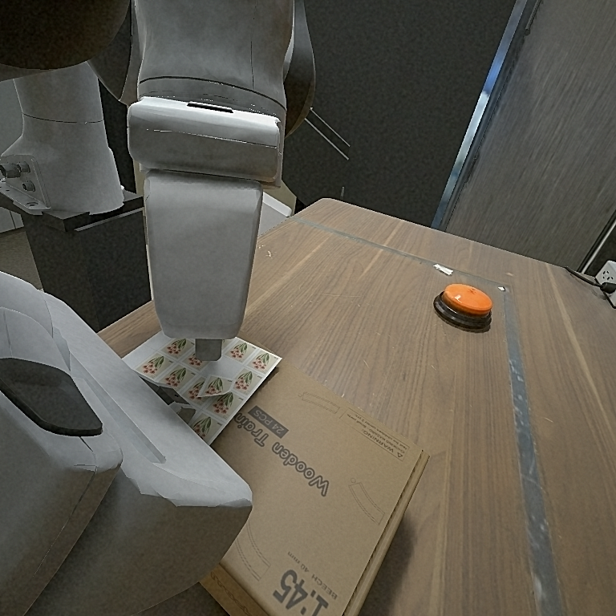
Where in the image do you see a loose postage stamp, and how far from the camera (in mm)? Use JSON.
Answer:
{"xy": [209, 387], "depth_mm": 263}

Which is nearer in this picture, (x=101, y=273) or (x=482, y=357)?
(x=482, y=357)

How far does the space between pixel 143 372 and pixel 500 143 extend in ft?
6.577

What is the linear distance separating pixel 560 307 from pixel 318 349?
0.492m

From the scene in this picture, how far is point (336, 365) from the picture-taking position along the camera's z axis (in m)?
0.418

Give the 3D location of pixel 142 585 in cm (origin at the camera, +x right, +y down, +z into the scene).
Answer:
(-5.2, 8.7, 11.2)

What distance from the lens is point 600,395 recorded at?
0.452 meters

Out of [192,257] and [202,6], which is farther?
[202,6]

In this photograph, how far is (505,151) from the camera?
5.701ft

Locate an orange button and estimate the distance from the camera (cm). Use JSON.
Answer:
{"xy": [462, 300], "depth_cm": 52.3}

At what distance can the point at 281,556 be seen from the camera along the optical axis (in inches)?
7.31

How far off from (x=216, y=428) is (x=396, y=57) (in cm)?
197.1

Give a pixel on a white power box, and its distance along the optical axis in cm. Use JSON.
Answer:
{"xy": [601, 280], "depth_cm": 74.5}

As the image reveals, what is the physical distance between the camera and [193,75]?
0.178 m

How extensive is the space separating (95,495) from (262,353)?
210mm

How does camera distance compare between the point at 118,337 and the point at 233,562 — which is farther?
the point at 118,337

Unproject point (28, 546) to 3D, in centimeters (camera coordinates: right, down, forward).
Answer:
(-6.3, 5.4, 8.0)

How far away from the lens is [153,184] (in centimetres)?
14.7

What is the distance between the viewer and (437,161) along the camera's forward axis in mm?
1825

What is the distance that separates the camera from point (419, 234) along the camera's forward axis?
0.837m
